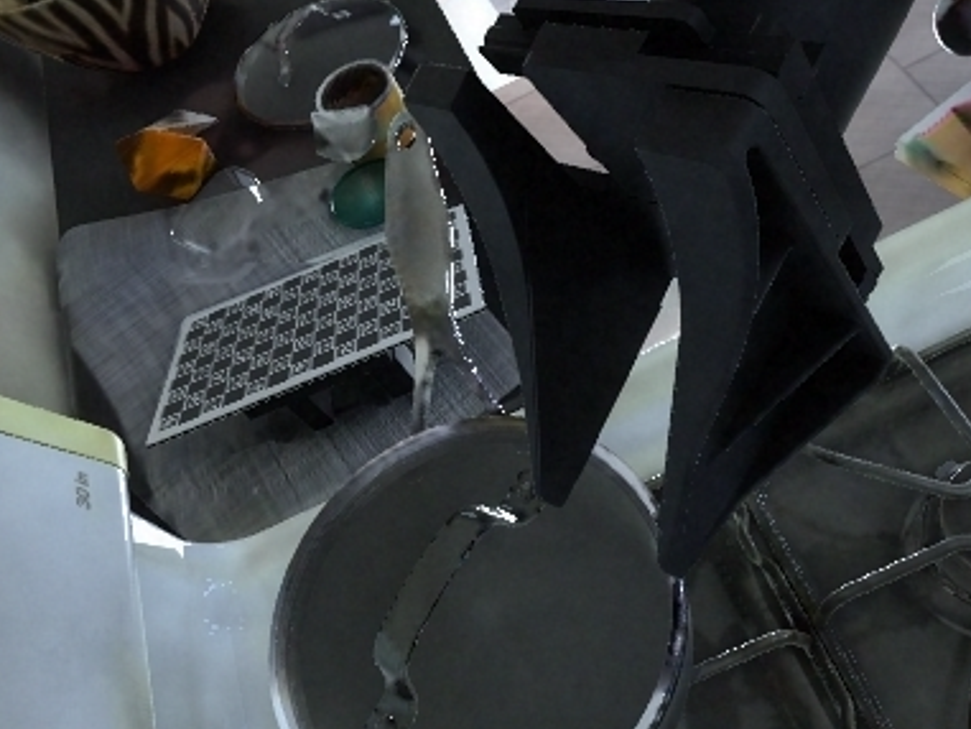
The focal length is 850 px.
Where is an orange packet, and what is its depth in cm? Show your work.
Position in the image: (154, 161)
Edges: (130, 180), (206, 142)
Apparent size = sqrt((206 - 130)^2 + (180 - 142)^2) = 85 px
True size: about 8.5 cm
Depth = focal length * true size / apparent size = 850 * 8.5 / 85 = 85.0 cm
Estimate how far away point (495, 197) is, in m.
0.204
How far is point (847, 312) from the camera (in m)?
0.196
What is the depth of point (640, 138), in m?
0.150
